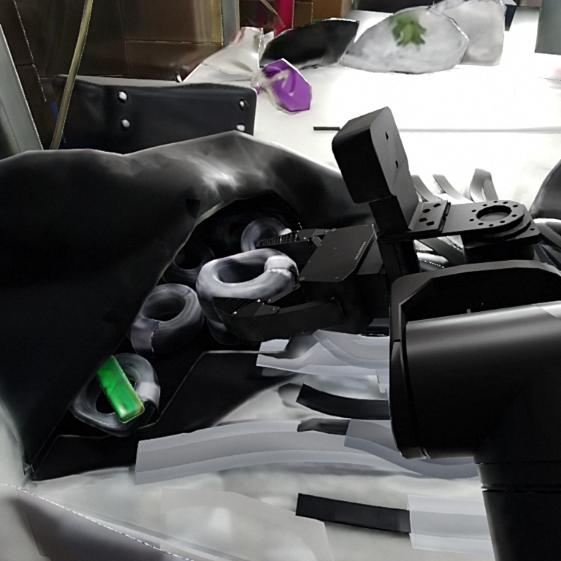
Need to know if the green lighter @ (120, 385) is further from the camera than the white plastic bag @ (440, 39).
No.
how much further is the translucent grey strips @ (419, 519) than the spot at pixel (481, 398) from the cam
Use inches. Roughly is fine. Answer in a sentence.
The translucent grey strips @ (419, 519) is 6 inches farther back.
Hey, which is nearer the camera, the spot at pixel (452, 291) or the whitish bag @ (246, 54)? Answer in a sentence.
The spot at pixel (452, 291) is the nearer one.
Would the spot at pixel (291, 301) be farther from the viewpoint than the spot at pixel (185, 214)?
No.
Which is closer to the camera if you compare the spot at pixel (478, 461) and the spot at pixel (101, 234)? Answer in a sentence.
That's the spot at pixel (478, 461).
